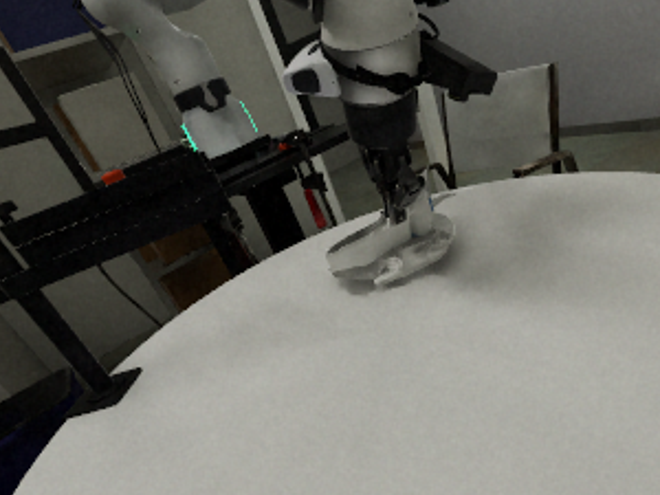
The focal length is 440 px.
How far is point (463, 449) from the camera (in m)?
0.328
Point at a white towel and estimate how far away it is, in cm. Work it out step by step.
Position in the image: (359, 256)
Endpoints: (380, 217), (421, 268)
Size in pixels = √((421 - 380)² + (268 - 217)²) = 65 px
Real size ≈ 8.7 cm
Distance = focal length × real size / size in pixels = 440 × 8.7 / 65 = 58.9 cm
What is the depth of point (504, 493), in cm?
28.7
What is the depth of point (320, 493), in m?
0.337
